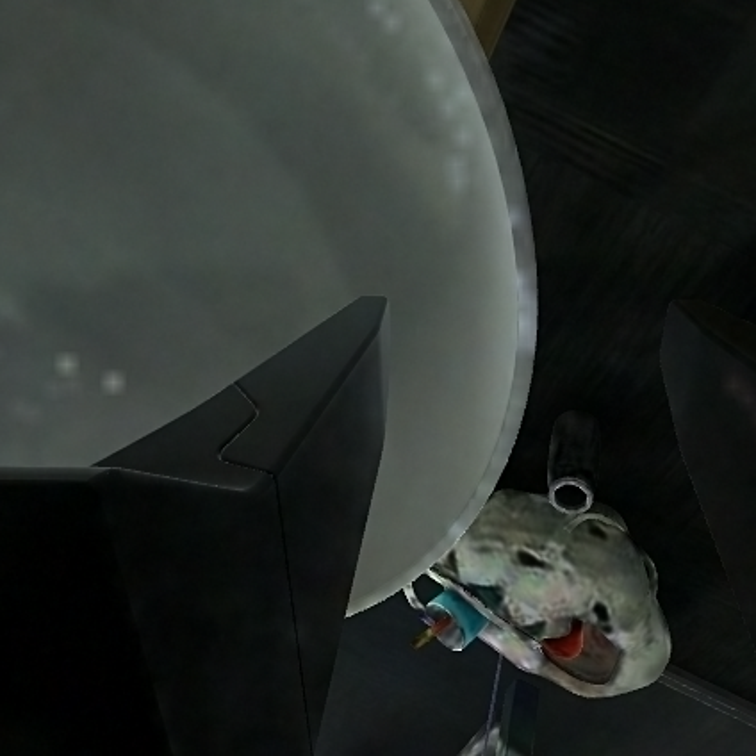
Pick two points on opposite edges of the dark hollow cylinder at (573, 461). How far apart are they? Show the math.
Actual size ≈ 7.6 cm
Edge pixels: (547, 461), (600, 461)
Size in the image = 600 - 547 = 53 px
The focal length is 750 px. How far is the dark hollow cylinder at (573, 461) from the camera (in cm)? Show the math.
Depth = focal length · actual size / size in the image = 750 · 7.6 / 53 = 107.5 cm
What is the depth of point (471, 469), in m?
0.127
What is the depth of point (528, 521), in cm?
117.5
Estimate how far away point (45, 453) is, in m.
0.187
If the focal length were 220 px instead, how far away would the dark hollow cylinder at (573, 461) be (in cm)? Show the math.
Depth = focal length · actual size / size in the image = 220 · 7.6 / 53 = 31.5 cm
